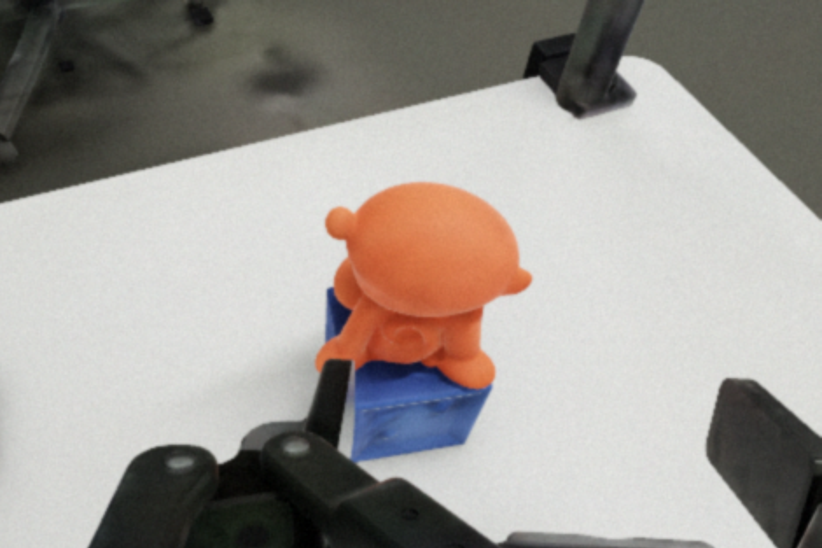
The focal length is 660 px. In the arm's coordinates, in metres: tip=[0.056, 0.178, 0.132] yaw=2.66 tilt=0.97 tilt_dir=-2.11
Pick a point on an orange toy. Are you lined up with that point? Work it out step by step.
Orange toy: pixel (417, 305)
Going straight down, the gripper lands at: (447, 518)
Offset right in the picture ≈ -0.027 m
Offset up in the picture ≈ 0.026 m
Picture right, in the arm's axes = (cos(yaw), sin(yaw)) = (cos(2.66), sin(2.66)) = (-0.886, 0.463)
Picture up, in the arm's axes = (-sin(yaw), cos(yaw)) = (-0.463, -0.886)
Move = offset right × picture right + offset up × picture up = -0.027 × (-0.886, 0.463) + 0.026 × (-0.463, -0.886) = (0.012, -0.036) m
Goal = tip + move = (0.056, 0.178) + (0.012, -0.036) = (0.068, 0.142) m
Distance to move = √(0.012² + (-0.036)²) = 0.038 m
Lined up (within 0.02 m)? 0.038 ≥ 0.02, so no
